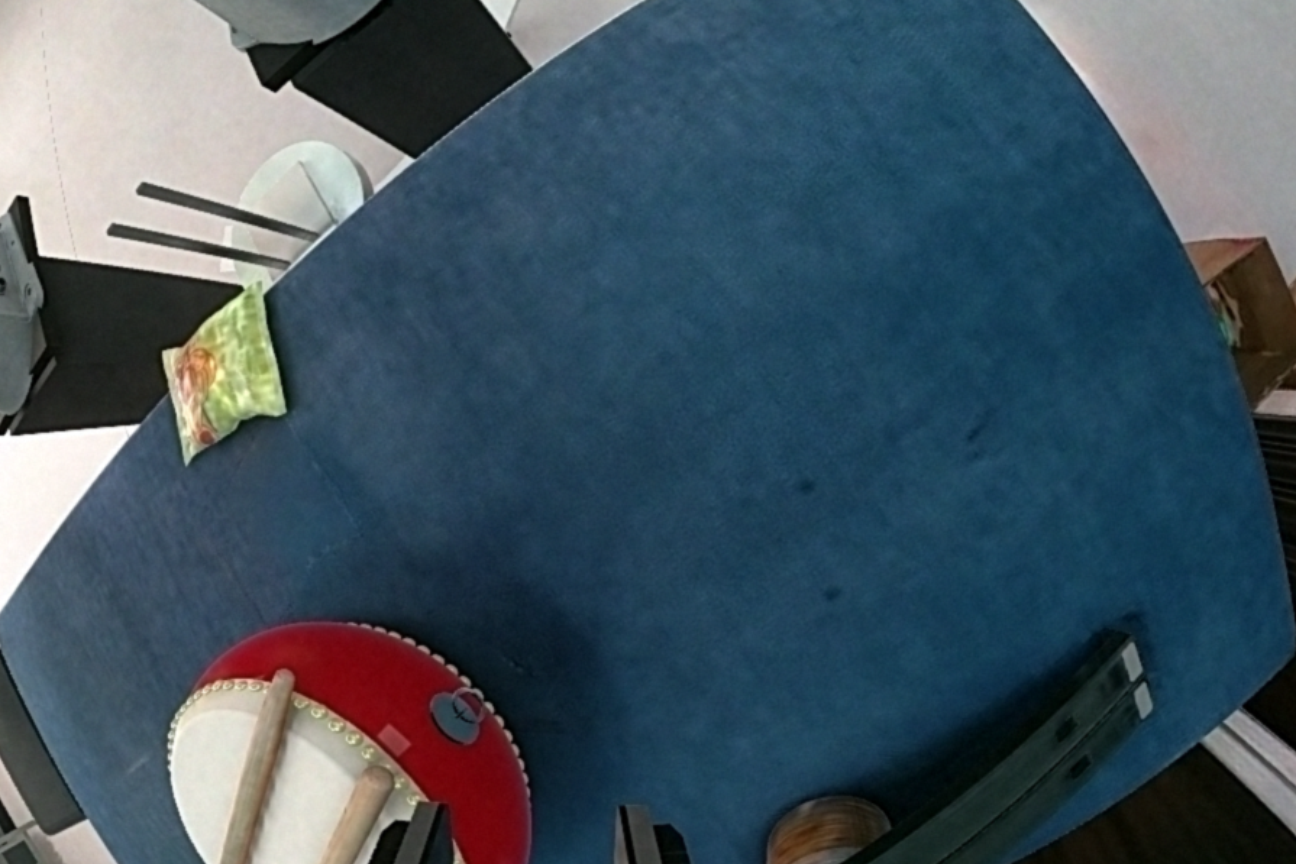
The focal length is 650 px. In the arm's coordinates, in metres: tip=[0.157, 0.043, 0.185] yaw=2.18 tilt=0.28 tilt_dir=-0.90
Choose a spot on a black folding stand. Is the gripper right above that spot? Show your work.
Black folding stand: at (969, 829)
Where the gripper would land: (664, 582)
Offset right in the image ≈ 0.174 m
Offset up in the image ≈ -0.108 m
Image right, in the arm's axes = (cos(yaw), sin(yaw)) = (cos(2.18), sin(2.18)) = (-0.572, 0.820)
Image up, in the arm's axes = (-sin(yaw), cos(yaw)) = (-0.820, -0.572)
Move = offset right × image right + offset up × image up = 0.174 × (-0.572, 0.820) + (-0.108) × (-0.820, -0.572) = (-0.011, 0.204) m
New position = tip + move = (0.157, 0.043) + (-0.011, 0.204) = (0.146, 0.247) m
Distance to move = √((-0.011)² + 0.204²) = 0.204 m
Lined up (within 0.02 m)? 0.204 ≥ 0.02, so no
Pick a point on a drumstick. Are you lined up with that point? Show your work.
Drumstick: at (346, 838)
Where the gripper would land: (664, 582)
Offset right in the image ≈ -0.121 m
Offset up in the image ≈ -0.100 m
Image right, in the arm's axes = (cos(yaw), sin(yaw)) = (cos(2.18), sin(2.18)) = (-0.572, 0.820)
Image up, in the arm's axes = (-sin(yaw), cos(yaw)) = (-0.820, -0.572)
Move = offset right × image right + offset up × image up = -0.121 × (-0.572, 0.820) + (-0.100) × (-0.820, -0.572) = (0.151, -0.042) m
New position = tip + move = (0.157, 0.043) + (0.151, -0.042) = (0.308, 0.001) m
Distance to move = √(0.151² + (-0.042)²) = 0.157 m
Lined up (within 0.02 m)? 0.157 ≥ 0.02, so no
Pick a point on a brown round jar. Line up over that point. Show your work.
Brown round jar: at (831, 829)
Where the gripper would land: (664, 582)
Offset right in the image ≈ 0.107 m
Offset up in the image ≈ -0.130 m
Image right, in the arm's axes = (cos(yaw), sin(yaw)) = (cos(2.18), sin(2.18)) = (-0.572, 0.820)
Image up, in the arm's axes = (-sin(yaw), cos(yaw)) = (-0.820, -0.572)
Move = offset right × image right + offset up × image up = 0.107 × (-0.572, 0.820) + (-0.130) × (-0.820, -0.572) = (0.045, 0.162) m
New position = tip + move = (0.157, 0.043) + (0.045, 0.162) = (0.202, 0.205) m
Distance to move = √(0.045² + 0.162²) = 0.168 m
Lined up to begin with (within 0.02 m)? 0.168 ≥ 0.02, so no
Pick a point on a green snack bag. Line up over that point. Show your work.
Green snack bag: at (216, 375)
Where the gripper would land: (664, 582)
Offset right in the image ≈ -0.287 m
Offset up in the image ≈ 0.116 m
Image right, in the arm's axes = (cos(yaw), sin(yaw)) = (cos(2.18), sin(2.18)) = (-0.572, 0.820)
Image up, in the arm's axes = (-sin(yaw), cos(yaw)) = (-0.820, -0.572)
Move = offset right × image right + offset up × image up = -0.287 × (-0.572, 0.820) + 0.116 × (-0.820, -0.572) = (0.069, -0.302) m
New position = tip + move = (0.157, 0.043) + (0.069, -0.302) = (0.226, -0.259) m
Distance to move = √(0.069² + (-0.302)²) = 0.310 m
Lined up to begin with (within 0.02 m)? 0.310 ≥ 0.02, so no
